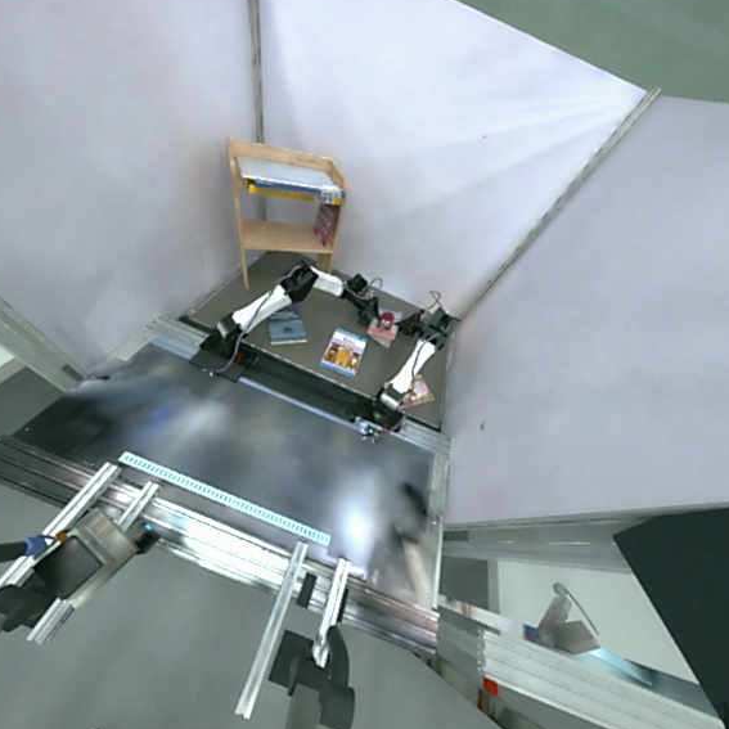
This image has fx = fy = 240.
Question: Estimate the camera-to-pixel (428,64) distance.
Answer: Looks like 82.9 centimetres.

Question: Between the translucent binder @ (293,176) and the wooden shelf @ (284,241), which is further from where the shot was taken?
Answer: Probably the wooden shelf.

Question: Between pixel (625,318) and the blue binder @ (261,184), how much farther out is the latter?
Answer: Approximately 22.1 centimetres.

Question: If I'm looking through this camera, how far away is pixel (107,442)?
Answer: 63.2 centimetres or so.

